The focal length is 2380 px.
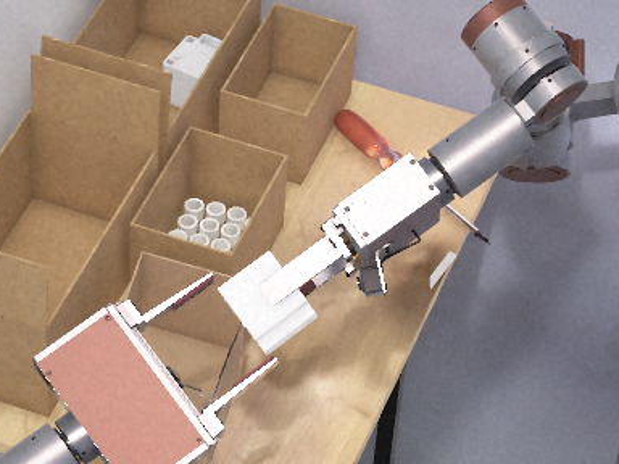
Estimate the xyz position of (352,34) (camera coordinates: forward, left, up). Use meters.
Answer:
(2.607, -0.047, 0.216)

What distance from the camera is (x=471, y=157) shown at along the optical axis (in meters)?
2.062

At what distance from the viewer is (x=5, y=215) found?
2475 mm

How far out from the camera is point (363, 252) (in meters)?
2.022

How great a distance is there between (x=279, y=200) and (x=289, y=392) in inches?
8.75

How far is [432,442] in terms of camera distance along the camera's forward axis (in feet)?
10.156

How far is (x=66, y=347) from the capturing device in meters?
2.035

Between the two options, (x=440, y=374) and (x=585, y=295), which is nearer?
(x=585, y=295)

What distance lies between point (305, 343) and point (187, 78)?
1.197 feet

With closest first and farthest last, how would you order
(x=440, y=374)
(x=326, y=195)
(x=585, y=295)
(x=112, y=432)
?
(x=112, y=432)
(x=326, y=195)
(x=585, y=295)
(x=440, y=374)

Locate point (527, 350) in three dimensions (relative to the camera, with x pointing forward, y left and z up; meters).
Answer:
(2.914, -0.267, -0.145)

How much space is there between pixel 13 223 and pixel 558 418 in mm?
817

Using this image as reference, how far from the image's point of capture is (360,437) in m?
2.342

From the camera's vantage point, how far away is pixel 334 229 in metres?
2.025

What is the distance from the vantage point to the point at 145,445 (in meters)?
2.019

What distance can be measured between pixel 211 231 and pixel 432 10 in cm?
35.4

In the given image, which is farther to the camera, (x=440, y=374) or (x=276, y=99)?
(x=440, y=374)
